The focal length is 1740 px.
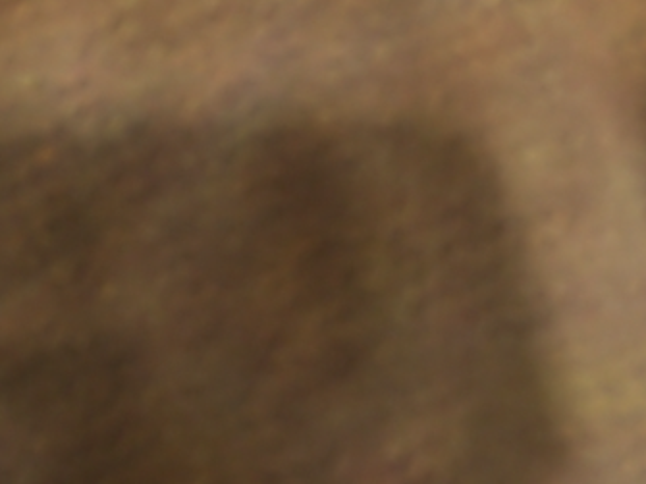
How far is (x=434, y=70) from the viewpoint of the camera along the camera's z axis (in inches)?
4.26

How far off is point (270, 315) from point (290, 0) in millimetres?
20

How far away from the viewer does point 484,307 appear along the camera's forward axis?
10.8 cm

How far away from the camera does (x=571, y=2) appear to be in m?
0.11

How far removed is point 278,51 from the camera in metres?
0.11

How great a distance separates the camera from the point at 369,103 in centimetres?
10.8

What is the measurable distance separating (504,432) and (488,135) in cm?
1.8

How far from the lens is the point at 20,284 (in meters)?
0.11

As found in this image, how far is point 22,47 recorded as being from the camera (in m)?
0.11

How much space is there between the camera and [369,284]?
0.354ft

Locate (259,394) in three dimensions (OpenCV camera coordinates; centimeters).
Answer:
(-0.4, 0.9, 10.8)

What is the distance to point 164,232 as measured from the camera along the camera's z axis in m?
0.11

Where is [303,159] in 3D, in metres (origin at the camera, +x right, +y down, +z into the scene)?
(-0.001, -0.005, 0.108)

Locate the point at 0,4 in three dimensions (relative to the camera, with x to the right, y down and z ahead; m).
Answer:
(-0.020, -0.015, 0.108)

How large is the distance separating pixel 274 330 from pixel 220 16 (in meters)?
0.02
